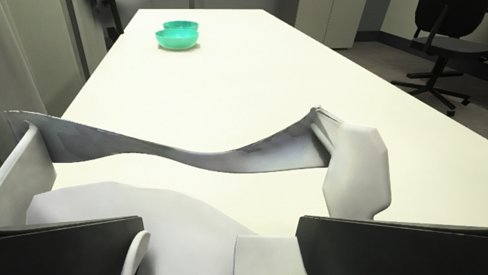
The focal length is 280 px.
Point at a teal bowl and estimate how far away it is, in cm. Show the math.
Location: (184, 36)
Opposite edges: (156, 38), (198, 38)
Size in pixels = 198 - 156 = 42 px
Physical size: about 13.8 cm
Distance = focal length * physical size / size in pixels = 280 * 13.8 / 42 = 92.0 cm
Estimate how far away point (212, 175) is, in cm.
39.0
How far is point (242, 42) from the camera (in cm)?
102.8
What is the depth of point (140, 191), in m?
0.15
